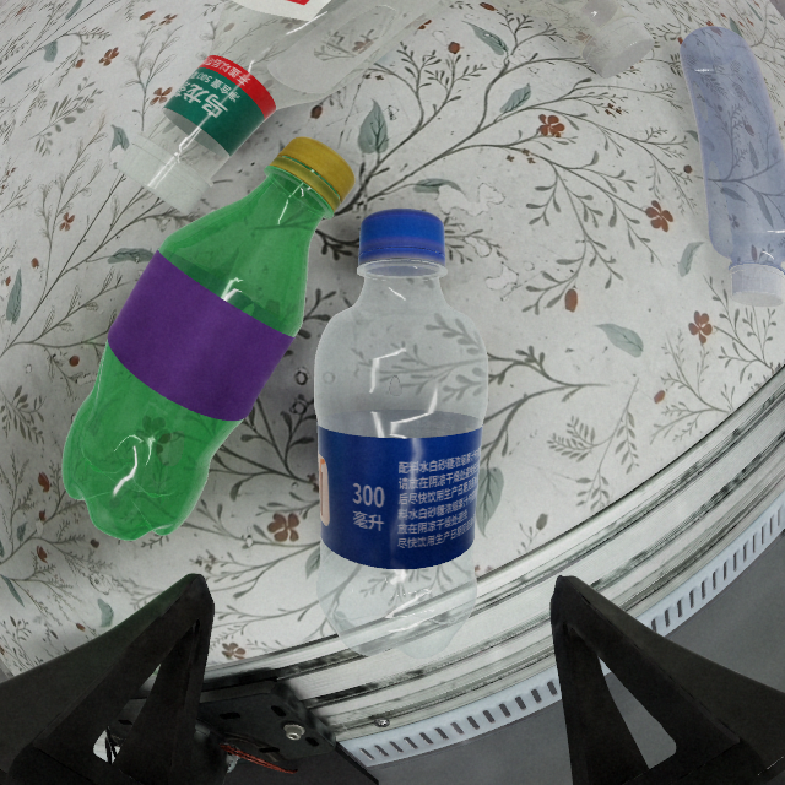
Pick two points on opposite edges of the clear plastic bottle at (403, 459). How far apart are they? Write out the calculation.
Physical size ≈ 5.1 cm
Edge pixels: (318, 459), (479, 459)
Size in the image = 479 − 318 = 161 px
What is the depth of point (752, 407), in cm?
17.1
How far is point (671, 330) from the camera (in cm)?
16.5
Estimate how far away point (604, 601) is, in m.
0.07
